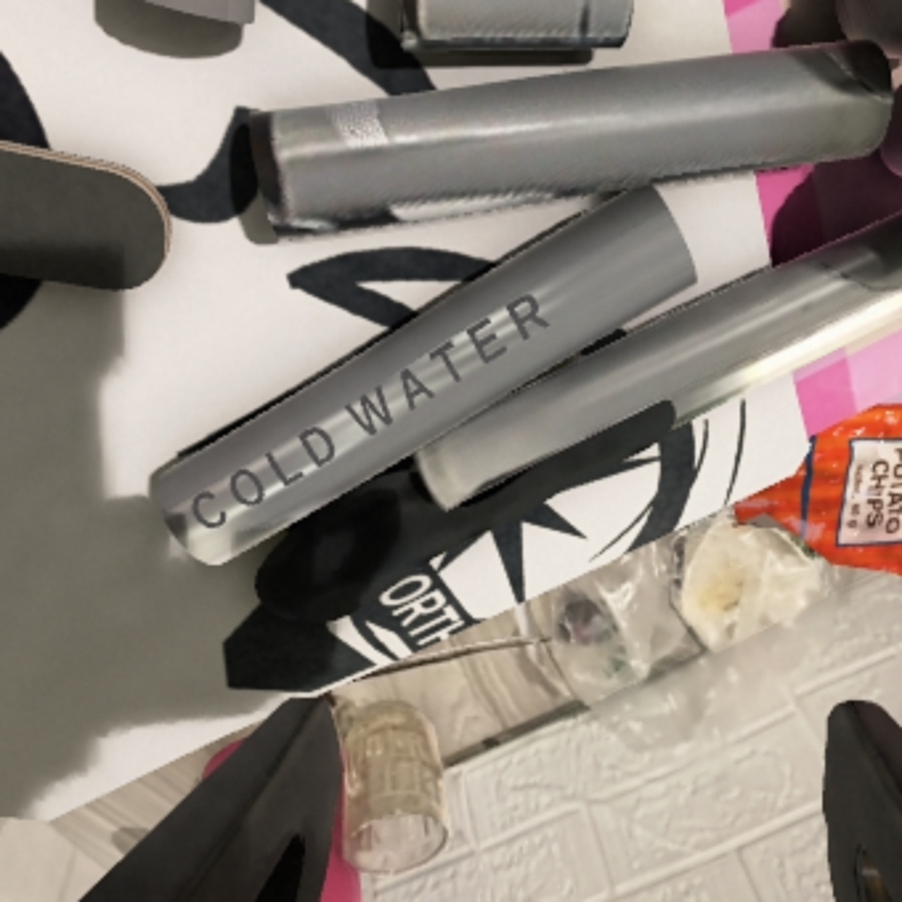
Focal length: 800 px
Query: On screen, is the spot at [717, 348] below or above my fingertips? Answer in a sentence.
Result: The spot at [717, 348] appears above the fingertips in the picture.
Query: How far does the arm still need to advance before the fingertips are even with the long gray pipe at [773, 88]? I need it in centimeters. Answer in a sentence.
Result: Looking down the gripper's axis, the fingertips are behind the long gray pipe at [773, 88] by 13.6 centimeters.
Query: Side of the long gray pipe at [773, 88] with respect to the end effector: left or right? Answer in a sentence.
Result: The lateral correction needed for the long gray pipe at [773, 88] is to the right.
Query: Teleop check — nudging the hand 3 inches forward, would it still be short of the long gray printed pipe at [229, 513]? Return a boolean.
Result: true
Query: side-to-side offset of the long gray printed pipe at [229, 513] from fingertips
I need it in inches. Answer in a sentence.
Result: The horizontal offset in the image from the tool tip to the long gray printed pipe at [229, 513] is 3.5 inches left.
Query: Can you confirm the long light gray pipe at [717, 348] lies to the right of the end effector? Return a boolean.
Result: true
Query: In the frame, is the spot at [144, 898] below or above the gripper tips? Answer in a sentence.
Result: The spot at [144, 898] appears below the gripper tips in the frame.
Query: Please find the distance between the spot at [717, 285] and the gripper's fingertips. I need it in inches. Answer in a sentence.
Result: The gap between the jaw tips and the spot at [717, 285] is about 6.5 inches.
